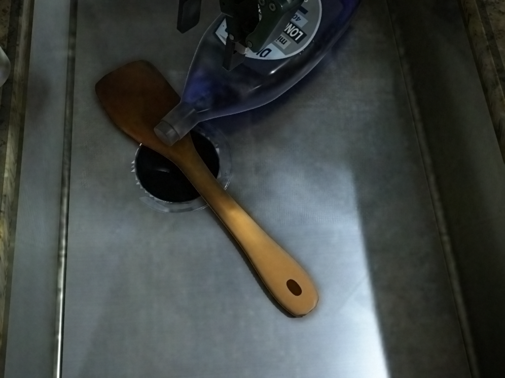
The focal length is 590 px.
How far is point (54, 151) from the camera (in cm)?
56.5
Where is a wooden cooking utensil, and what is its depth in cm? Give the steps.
Location: (125, 102)
Opposite edges: (114, 69), (309, 312)
Apparent size = sqrt((309 - 114)^2 + (312 - 69)^2) = 312 px
Physical size: about 33.4 cm
Distance from the camera = focal length * physical size / apparent size = 590 * 33.4 / 312 = 63.2 cm
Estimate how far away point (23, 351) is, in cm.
43.3
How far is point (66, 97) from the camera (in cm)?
62.9
